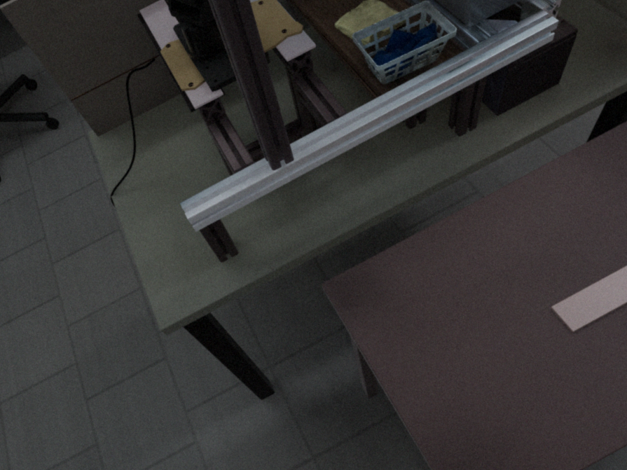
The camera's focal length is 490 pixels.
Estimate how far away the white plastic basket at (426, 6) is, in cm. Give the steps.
Real size ~ 15.4 cm
Edges: (365, 60), (450, 21)
Apparent size = sqrt((450 - 365)**2 + (60 - 21)**2) = 94 px
Distance from the camera = focal length * real size / apparent size = 490 * 15.4 / 94 = 80.3 cm
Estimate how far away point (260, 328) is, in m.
1.66
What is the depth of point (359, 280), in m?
0.86
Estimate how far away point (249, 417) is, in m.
1.53
